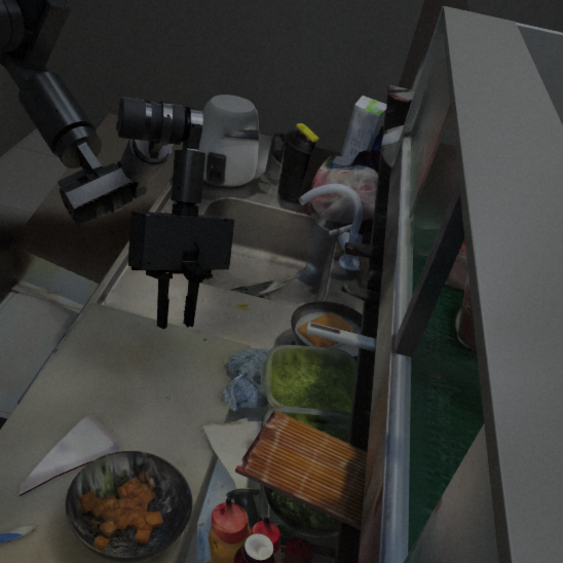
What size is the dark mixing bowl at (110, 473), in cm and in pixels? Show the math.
Real span ≈ 17.2 cm
Edges: (65, 507), (192, 507)
Span in the image = 192 - 65 = 127 px
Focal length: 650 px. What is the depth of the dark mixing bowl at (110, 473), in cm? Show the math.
Depth = focal length * real span / span in the image = 650 * 17.2 / 127 = 88.0 cm
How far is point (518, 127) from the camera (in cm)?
77.7
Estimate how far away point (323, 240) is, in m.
1.82
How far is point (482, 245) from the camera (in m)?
0.55
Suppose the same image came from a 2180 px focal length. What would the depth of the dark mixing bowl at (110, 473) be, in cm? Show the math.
Depth = focal length * real span / span in the image = 2180 * 17.2 / 127 = 295.2 cm
